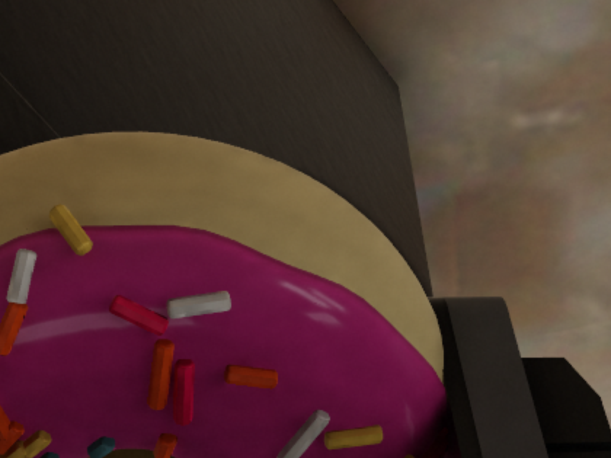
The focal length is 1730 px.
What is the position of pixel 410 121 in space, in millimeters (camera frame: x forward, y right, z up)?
(402, 24, 25)

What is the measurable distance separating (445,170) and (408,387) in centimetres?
28.0

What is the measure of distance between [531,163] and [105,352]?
0.967 feet

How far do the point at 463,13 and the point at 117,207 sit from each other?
0.26m

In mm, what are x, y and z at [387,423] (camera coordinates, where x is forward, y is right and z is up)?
(134, 6, -15)

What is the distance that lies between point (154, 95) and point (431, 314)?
124 mm

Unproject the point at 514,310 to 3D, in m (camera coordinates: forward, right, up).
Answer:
(0.444, 0.053, -0.021)

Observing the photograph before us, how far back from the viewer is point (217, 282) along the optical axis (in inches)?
4.98

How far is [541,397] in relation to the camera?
0.14 metres

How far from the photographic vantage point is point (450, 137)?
1.332 ft

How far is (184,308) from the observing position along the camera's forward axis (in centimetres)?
12.5

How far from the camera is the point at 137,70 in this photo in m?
0.26

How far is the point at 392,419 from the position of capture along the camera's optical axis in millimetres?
134

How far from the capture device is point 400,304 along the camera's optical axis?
0.14 meters

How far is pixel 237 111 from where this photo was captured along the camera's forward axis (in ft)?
0.95

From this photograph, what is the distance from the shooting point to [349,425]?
0.437ft
